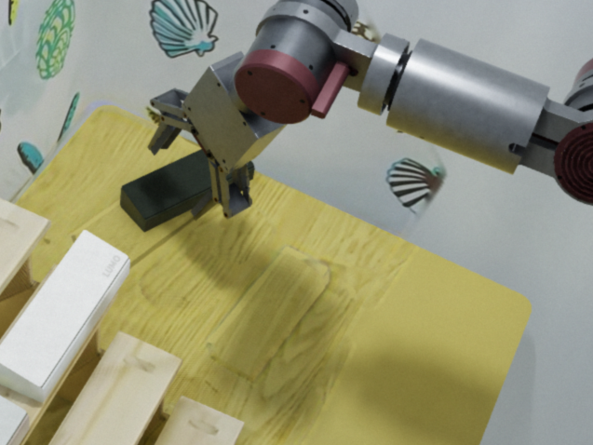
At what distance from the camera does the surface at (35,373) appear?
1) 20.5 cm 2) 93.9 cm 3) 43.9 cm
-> 2)
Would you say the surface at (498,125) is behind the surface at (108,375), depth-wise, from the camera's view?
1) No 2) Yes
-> 1)
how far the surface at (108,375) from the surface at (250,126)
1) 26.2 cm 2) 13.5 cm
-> 1)
